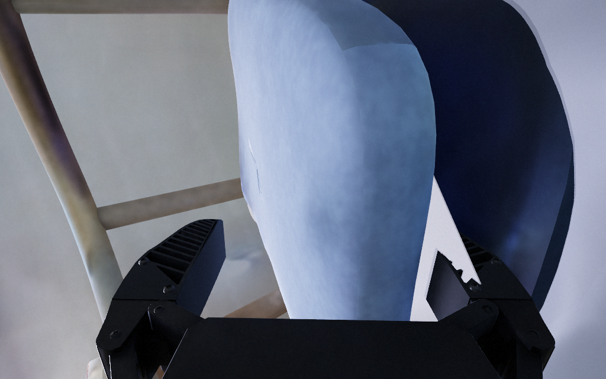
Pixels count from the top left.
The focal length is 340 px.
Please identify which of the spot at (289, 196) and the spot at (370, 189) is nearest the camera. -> the spot at (370, 189)
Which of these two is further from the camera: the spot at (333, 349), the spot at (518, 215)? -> the spot at (518, 215)
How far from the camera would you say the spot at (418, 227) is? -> Depth: 140 millimeters.
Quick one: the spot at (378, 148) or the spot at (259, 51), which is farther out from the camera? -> Probably the spot at (259, 51).
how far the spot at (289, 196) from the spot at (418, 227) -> It comes to 72 millimeters.
